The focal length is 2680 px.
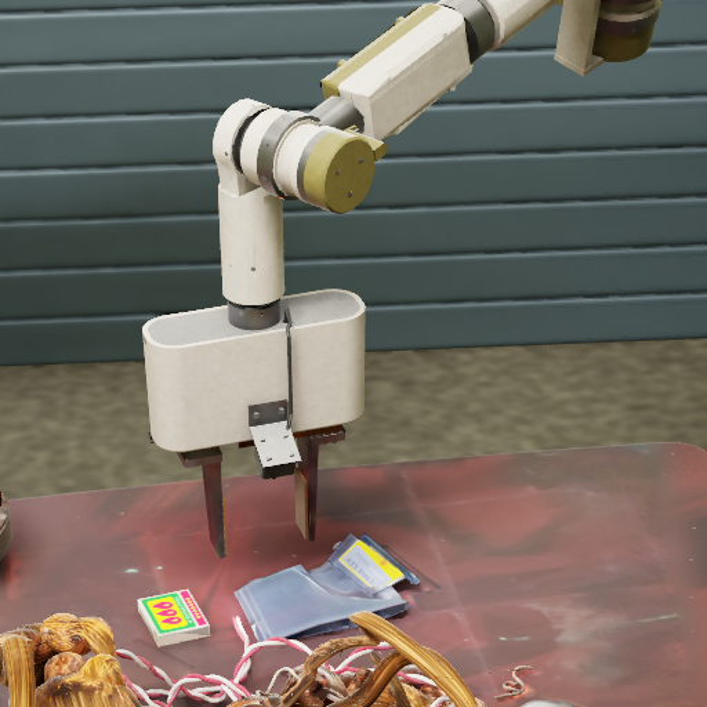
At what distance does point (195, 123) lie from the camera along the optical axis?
141.01 inches

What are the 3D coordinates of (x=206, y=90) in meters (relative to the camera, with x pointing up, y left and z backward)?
(0.349, 0.195, -3.560)

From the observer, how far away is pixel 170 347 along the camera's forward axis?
1.79 metres

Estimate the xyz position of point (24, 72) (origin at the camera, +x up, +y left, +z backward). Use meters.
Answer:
(0.369, 0.433, -3.527)

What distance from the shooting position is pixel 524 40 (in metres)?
3.56

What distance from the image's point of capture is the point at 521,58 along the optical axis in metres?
3.58

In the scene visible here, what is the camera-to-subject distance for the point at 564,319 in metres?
3.77

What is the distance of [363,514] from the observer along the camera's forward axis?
2042 mm

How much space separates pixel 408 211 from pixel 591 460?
1.59 m

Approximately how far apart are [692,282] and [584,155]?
25.7 centimetres

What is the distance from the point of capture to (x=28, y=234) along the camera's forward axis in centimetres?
363.9

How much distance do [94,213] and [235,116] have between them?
1.92 metres

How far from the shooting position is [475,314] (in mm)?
3755

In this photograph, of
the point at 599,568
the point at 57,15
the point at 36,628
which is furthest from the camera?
the point at 57,15

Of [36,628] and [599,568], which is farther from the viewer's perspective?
[599,568]

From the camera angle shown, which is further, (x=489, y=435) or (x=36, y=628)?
(x=489, y=435)

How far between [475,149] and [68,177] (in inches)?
21.67
